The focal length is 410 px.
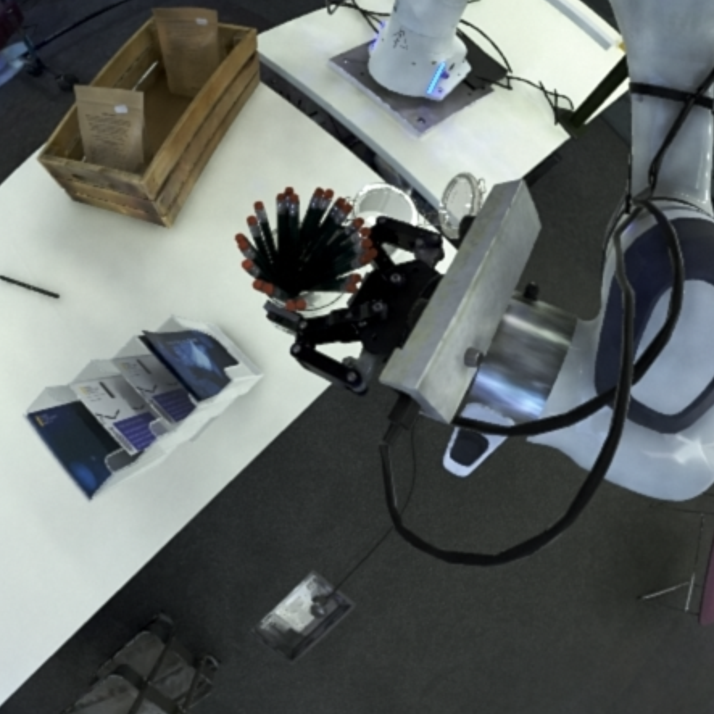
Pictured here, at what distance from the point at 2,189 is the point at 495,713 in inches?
91.60

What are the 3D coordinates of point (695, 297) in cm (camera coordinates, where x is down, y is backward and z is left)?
(-2.8, -14.0, -15.1)

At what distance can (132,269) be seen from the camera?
0.572 m

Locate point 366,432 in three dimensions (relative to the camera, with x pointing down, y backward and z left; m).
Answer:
(0.245, -1.320, -0.032)

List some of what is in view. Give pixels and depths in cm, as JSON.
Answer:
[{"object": "trolley", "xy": [168, 680], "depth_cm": 96.9}, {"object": "clear leaflet holder", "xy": [55, 397], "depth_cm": 30.4}]

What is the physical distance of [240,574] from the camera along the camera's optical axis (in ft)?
3.859

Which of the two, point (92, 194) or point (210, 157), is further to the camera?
point (210, 157)

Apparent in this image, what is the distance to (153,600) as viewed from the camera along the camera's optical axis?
110.7 cm

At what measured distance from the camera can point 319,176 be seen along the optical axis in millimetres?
647

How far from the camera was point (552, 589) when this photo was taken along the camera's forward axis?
132.9 cm

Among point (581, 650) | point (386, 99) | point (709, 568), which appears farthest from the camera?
point (581, 650)

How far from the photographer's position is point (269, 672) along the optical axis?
1.122m

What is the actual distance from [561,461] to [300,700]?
133.0cm

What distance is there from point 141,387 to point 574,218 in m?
1.852

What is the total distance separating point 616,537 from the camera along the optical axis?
1409mm

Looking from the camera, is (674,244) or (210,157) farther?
(210,157)

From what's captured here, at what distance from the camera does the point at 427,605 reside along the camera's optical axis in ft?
4.103

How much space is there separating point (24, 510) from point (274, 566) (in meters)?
0.885
